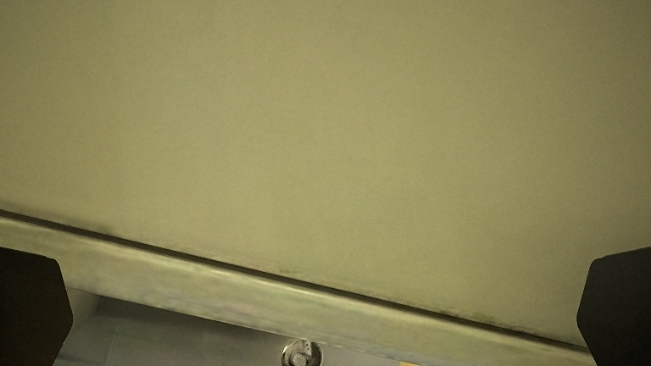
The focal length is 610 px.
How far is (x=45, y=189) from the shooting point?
15.0 centimetres

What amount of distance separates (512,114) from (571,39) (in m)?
0.022

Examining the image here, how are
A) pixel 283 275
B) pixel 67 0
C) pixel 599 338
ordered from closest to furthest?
pixel 599 338, pixel 67 0, pixel 283 275

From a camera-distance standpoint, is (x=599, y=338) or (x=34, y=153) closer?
(x=599, y=338)

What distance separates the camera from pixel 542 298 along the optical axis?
0.556 ft

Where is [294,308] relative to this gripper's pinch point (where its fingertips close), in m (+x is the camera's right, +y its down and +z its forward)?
(-0.008, 0.019, 0.076)

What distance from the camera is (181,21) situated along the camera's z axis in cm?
13.9

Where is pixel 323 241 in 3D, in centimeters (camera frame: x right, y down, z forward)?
(-0.1, 1.5, 15.9)

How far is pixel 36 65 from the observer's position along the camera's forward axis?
0.461 feet

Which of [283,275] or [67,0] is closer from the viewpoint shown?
[67,0]

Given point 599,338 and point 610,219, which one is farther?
point 610,219

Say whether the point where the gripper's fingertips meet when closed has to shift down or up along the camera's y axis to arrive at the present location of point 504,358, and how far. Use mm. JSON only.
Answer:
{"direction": "down", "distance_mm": 34}

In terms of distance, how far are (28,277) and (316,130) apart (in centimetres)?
8.5

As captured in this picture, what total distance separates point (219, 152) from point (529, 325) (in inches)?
3.86

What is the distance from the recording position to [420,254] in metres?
0.162

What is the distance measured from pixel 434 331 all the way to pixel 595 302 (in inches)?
3.48

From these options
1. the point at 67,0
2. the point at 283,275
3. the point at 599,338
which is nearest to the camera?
the point at 599,338

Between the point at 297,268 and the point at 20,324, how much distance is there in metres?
0.092

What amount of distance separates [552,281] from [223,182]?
9.3cm

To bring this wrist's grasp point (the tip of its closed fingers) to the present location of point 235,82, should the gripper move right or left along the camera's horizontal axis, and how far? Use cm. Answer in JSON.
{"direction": "left", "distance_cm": 2.1}

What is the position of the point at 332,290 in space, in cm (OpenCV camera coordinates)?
(0.2, 2.9, 16.5)

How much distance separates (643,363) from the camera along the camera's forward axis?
7.1 centimetres

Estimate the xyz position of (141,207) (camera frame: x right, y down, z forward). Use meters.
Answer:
(-0.046, 0.006, 0.153)

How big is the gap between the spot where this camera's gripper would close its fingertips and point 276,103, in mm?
70

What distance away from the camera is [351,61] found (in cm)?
14.5

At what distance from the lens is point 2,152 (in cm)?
14.7

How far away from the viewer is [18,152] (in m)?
0.147
